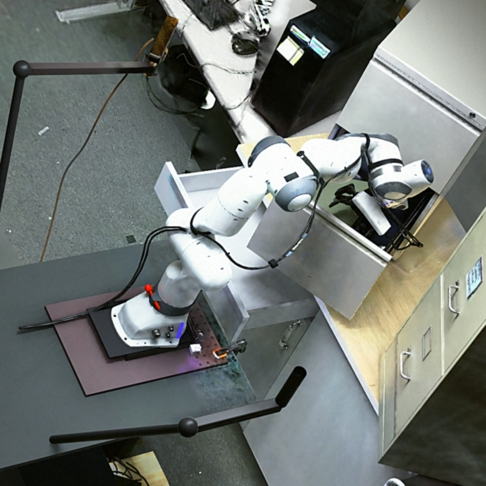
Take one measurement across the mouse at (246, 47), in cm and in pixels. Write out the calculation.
Actual size ≈ 10.1 cm
Opposite edges: (230, 47), (258, 47)
Size in pixels = 258 - 230 = 28 px
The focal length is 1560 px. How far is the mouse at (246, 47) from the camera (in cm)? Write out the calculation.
Depth = focal length × actual size / size in pixels = 1560 × 10.1 / 28 = 562.7 cm
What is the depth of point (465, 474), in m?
4.375
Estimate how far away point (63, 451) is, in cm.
412.1
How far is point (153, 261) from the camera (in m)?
4.628
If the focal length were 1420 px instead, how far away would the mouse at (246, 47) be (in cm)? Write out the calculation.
Depth = focal length × actual size / size in pixels = 1420 × 10.1 / 28 = 512.2 cm
